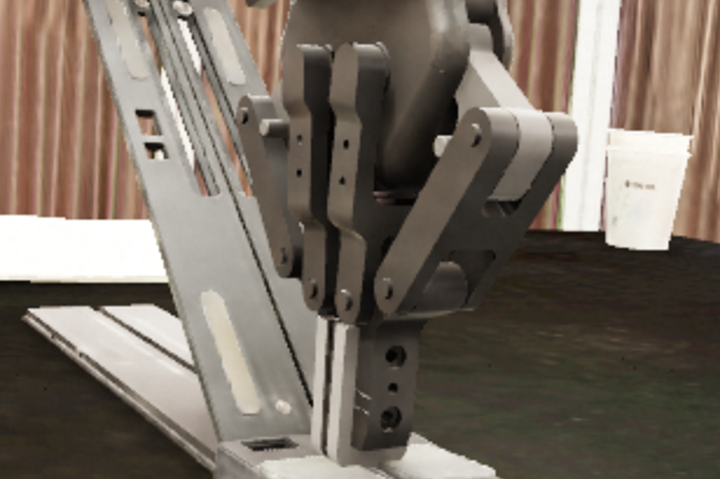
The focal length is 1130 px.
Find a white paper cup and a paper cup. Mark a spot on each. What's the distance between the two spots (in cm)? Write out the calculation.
White paper cup: pixel (637, 204), depth ≈ 97.8 cm
Paper cup: pixel (665, 139), depth ≈ 96.6 cm
Difference in the image plane ≈ 6.0 cm
Depth difference = 97.8 − 96.6 = 1.2 cm
Distance = √(difference in the image plane² + depth difference²) = √(6.0² + 1.2²) = 6.1 cm
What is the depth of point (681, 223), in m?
1.331
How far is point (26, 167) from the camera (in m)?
1.228
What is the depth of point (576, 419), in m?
0.404
